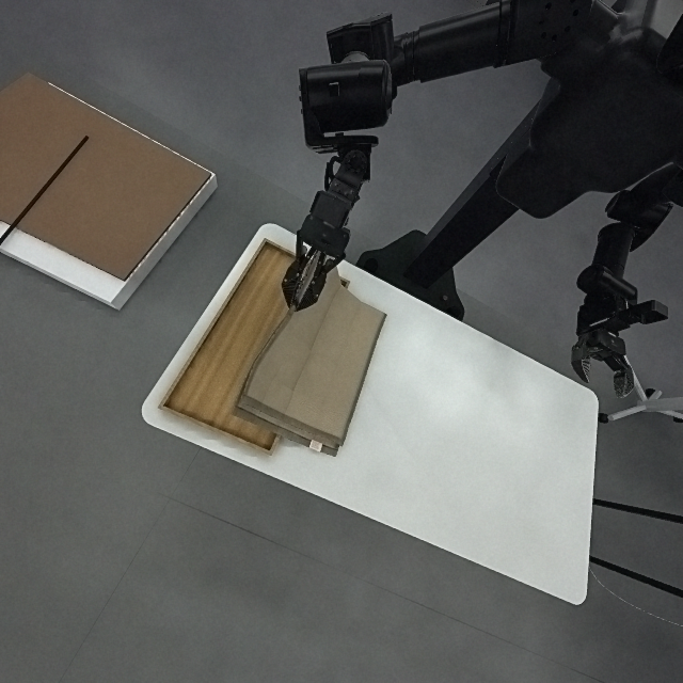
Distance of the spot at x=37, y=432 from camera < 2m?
yes

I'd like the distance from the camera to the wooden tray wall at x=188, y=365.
0.67m

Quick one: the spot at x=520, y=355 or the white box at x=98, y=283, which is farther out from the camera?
the white box at x=98, y=283

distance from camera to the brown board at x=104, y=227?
1.39m

